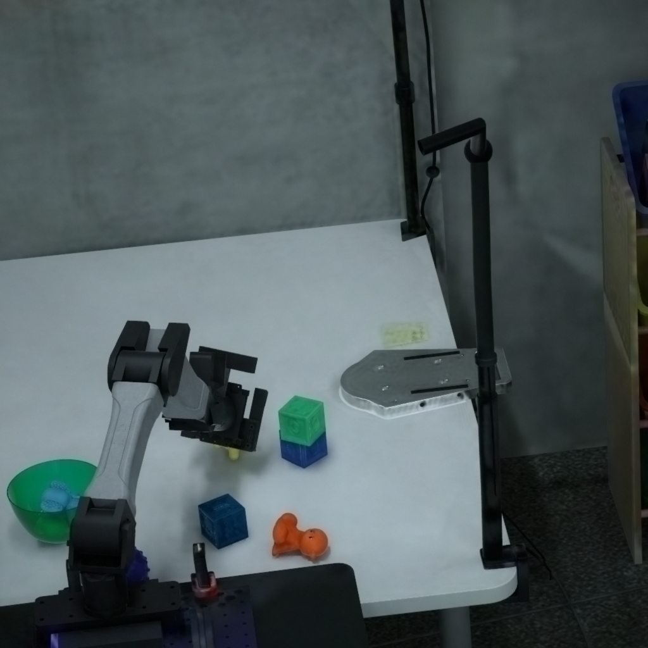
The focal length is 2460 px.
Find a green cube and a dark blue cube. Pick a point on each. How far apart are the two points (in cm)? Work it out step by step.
Green cube: at (296, 425), depth ≈ 387.2 cm
Dark blue cube: at (230, 525), depth ≈ 374.0 cm
Gap across the image ≈ 17.7 cm
Depth gap = 387.2 - 374.0 = 13.2 cm
Distance = √(gap across the image² + depth gap²) = √(17.7² + 13.2²) = 22.1 cm
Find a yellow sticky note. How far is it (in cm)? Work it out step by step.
Position in the image: (388, 333)
Edges: (383, 336), (427, 332)
Apparent span = √((427 - 383)² + (336 - 332)²) = 44 px
True span ≈ 7.7 cm
Depth = focal length · true span / apparent span = 2460 · 7.7 / 44 = 430.5 cm
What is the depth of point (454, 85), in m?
4.661
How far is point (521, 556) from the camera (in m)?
3.644
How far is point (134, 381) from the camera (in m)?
3.457
